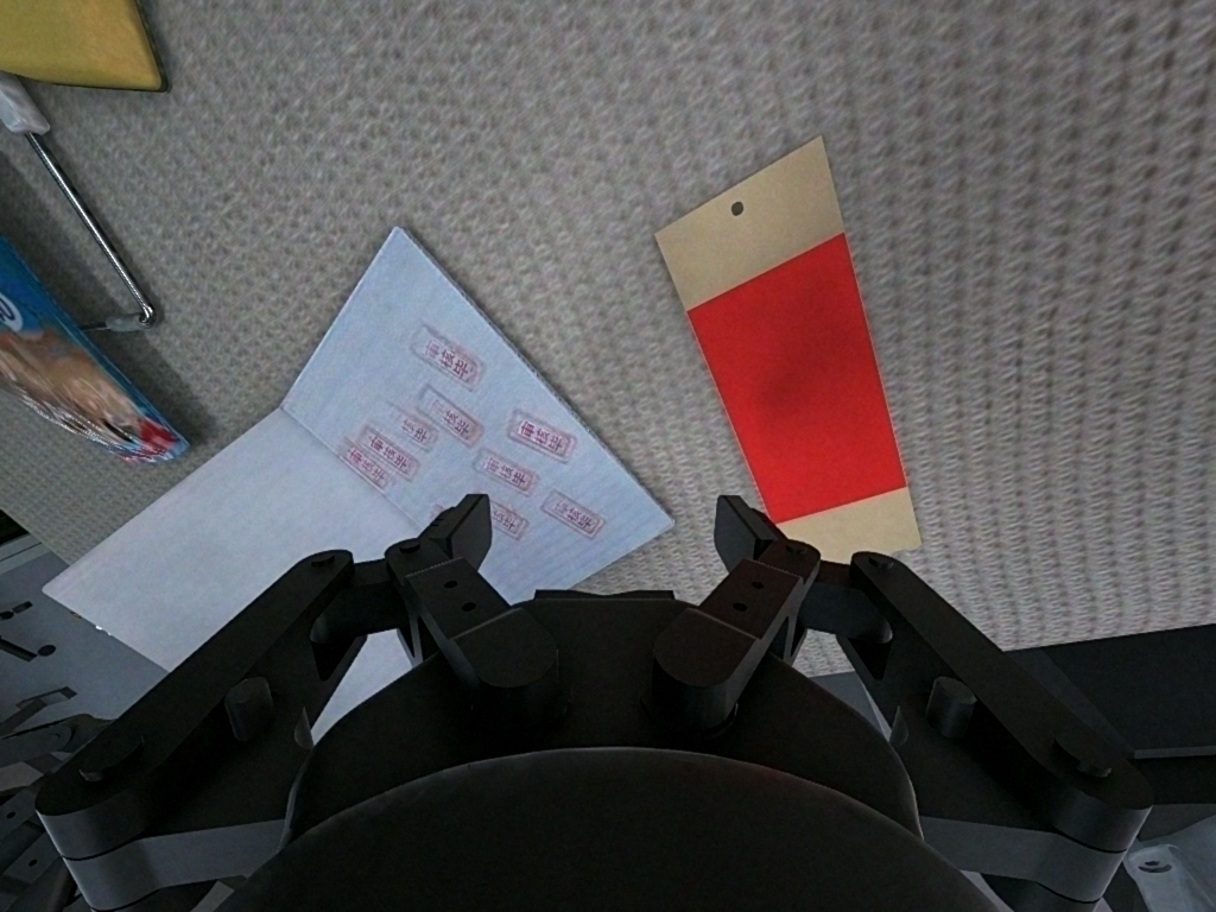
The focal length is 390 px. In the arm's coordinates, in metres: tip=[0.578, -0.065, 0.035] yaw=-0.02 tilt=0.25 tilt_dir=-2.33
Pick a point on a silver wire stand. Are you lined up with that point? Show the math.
Silver wire stand: pixel (23, 121)
Going straight down, the gripper lands at: (626, 436)
Error right in the picture ≈ -0.292 m
Error up in the picture ≈ 0.143 m
Picture right, in the arm's axes = (cos(yaw), sin(yaw)) = (cos(-0.02), sin(-0.02)) = (1.000, -0.020)
Picture up, in the arm's axes = (-sin(yaw), cos(yaw)) = (0.020, 1.000)
Move = error right × picture right + error up × picture up = -0.292 × (1.000, -0.020) + 0.143 × (0.020, 1.000) = (-0.289, 0.149) m
Target = tip + move = (0.578, -0.065) + (-0.289, 0.149) = (0.289, 0.084) m
Distance to move = √((-0.289)² + 0.149²) = 0.325 m
Lined up (within 0.02 m)? 0.325 ≥ 0.02, so no
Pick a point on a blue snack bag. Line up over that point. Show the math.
Blue snack bag: pixel (121, 424)
Going straight down, the gripper lands at: (626, 436)
Error right in the picture ≈ -0.311 m
Error up in the picture ≈ -0.007 m, ignoring height (the point only appears above the landing spot because of the viewpoint)
Picture right, in the arm's axes = (cos(yaw), sin(yaw)) = (cos(-0.02), sin(-0.02)) = (1.000, -0.020)
Picture up, in the arm's axes = (-sin(yaw), cos(yaw)) = (0.020, 1.000)
Move = error right × picture right + error up × picture up = -0.311 × (1.000, -0.020) + (-0.007) × (0.020, 1.000) = (-0.311, -0.001) m
Target = tip + move = (0.578, -0.065) + (-0.311, -0.001) = (0.267, -0.066) m
Distance to move = √((-0.311)² + (-0.001)²) = 0.311 m
Lined up before moving (within 0.02 m)? 0.311 ≥ 0.02, so no
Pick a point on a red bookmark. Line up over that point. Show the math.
Red bookmark: pixel (766, 362)
Going straight down, the gripper lands at: (626, 436)
Error right in the picture ≈ 0.066 m
Error up in the picture ≈ 0.045 m
Picture right, in the arm's axes = (cos(yaw), sin(yaw)) = (cos(-0.02), sin(-0.02)) = (1.000, -0.020)
Picture up, in the arm's axes = (-sin(yaw), cos(yaw)) = (0.020, 1.000)
Move = error right × picture right + error up × picture up = 0.066 × (1.000, -0.020) + 0.045 × (0.020, 1.000) = (0.067, 0.044) m
Target = tip + move = (0.578, -0.065) + (0.067, 0.044) = (0.645, -0.021) m
Distance to move = √(0.067² + 0.044²) = 0.080 m
Lined up before moving (within 0.02 m)? 0.080 ≥ 0.02, so no
